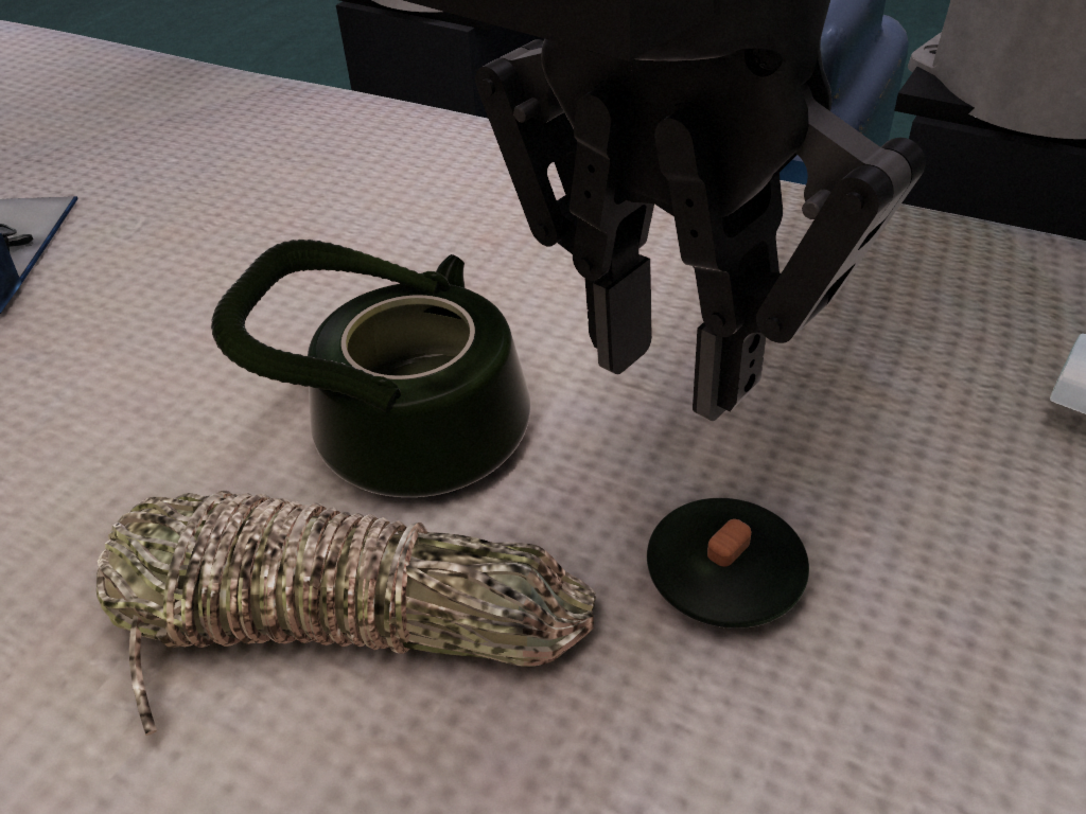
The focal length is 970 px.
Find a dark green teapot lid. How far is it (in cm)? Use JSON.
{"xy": [769, 573], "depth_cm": 35.7}
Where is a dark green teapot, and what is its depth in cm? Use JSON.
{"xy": [436, 393], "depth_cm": 38.3}
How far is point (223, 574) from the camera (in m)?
0.342
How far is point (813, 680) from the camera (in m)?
0.344
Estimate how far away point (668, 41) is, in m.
0.215
